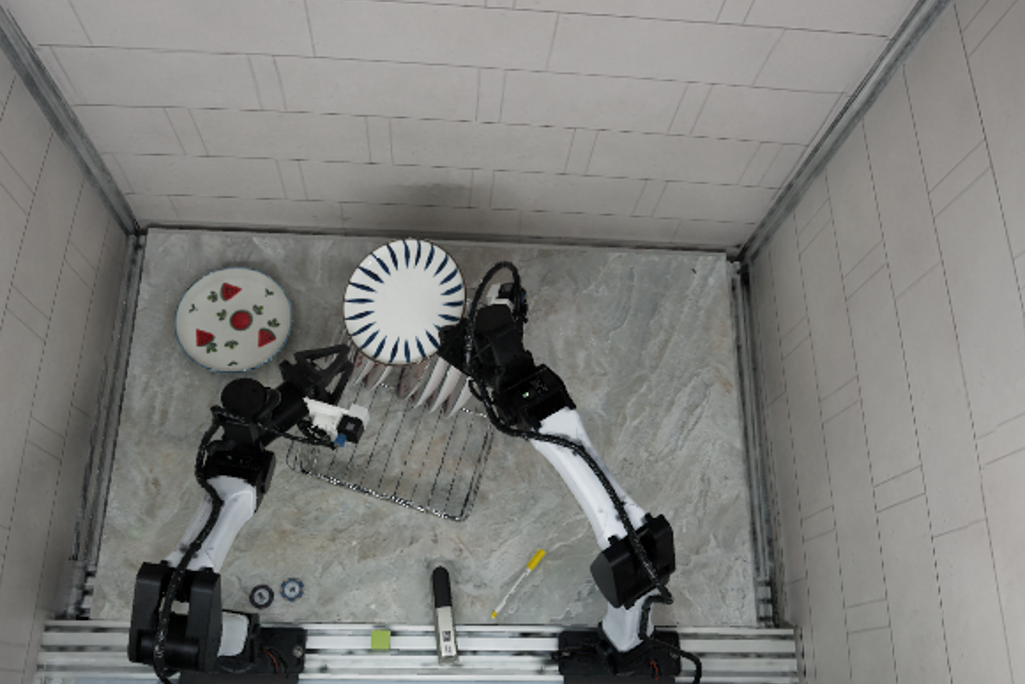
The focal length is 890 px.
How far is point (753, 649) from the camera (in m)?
1.50
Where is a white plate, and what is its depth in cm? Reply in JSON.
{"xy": [387, 311], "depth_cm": 137.9}
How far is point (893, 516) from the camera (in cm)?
123.7
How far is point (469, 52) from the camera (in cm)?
125.5
